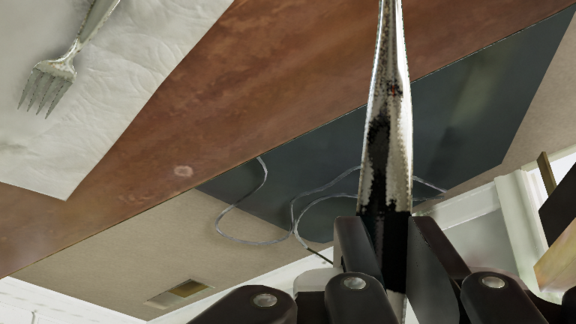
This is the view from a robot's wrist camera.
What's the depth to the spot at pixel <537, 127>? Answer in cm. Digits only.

177

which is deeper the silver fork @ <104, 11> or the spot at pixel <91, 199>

spot at pixel <91, 199>

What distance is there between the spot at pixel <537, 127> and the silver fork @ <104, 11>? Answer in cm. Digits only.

164

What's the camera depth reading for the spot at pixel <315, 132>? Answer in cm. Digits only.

174

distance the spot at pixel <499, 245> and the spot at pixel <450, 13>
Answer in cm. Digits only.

165

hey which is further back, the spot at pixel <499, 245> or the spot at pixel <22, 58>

spot at pixel <499, 245>

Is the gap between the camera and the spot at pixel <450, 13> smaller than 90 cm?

yes

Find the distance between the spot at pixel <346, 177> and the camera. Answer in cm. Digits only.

193

